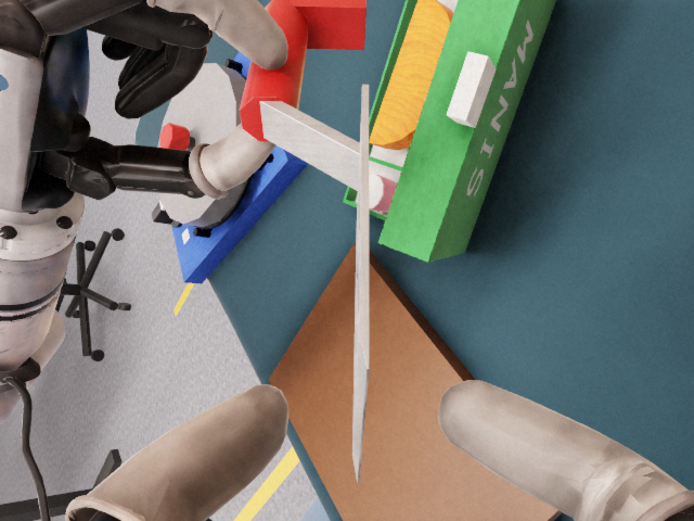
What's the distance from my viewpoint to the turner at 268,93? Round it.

18 centimetres

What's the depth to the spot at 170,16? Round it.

19 centimetres

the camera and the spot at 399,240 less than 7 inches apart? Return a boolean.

false

